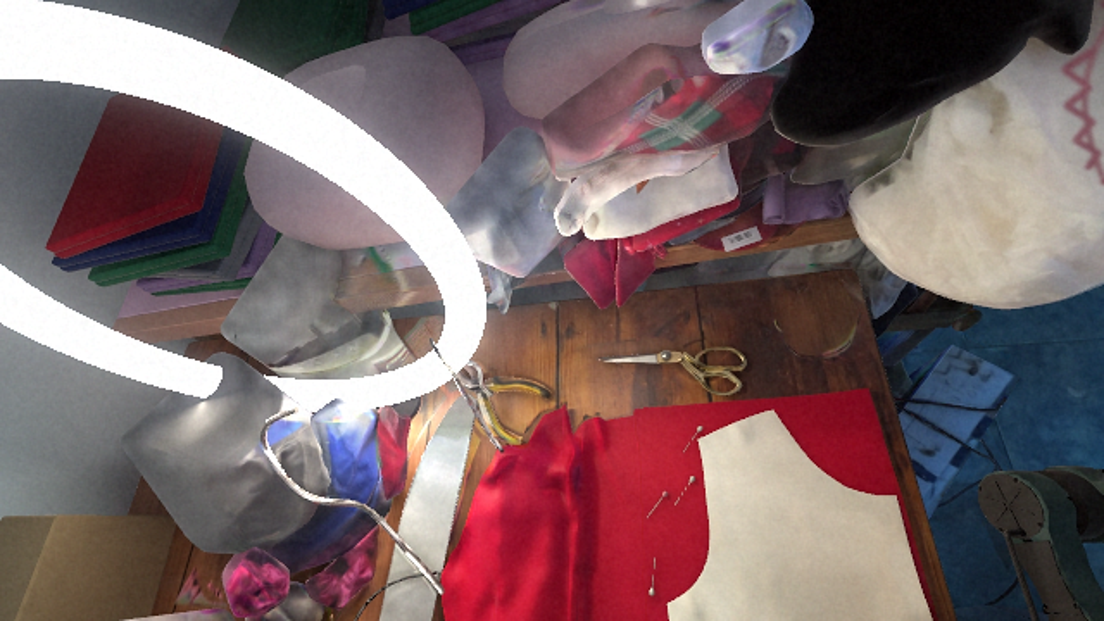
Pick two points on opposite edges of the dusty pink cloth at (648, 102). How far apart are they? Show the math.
Physical span ≈ 21.7 cm
Endpoints: (541, 126), (788, 73)
Apparent span = √((788 − 541)² + (126 − 73)²) = 253 px
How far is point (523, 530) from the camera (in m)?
0.562
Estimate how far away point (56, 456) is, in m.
0.785
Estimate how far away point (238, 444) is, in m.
0.548
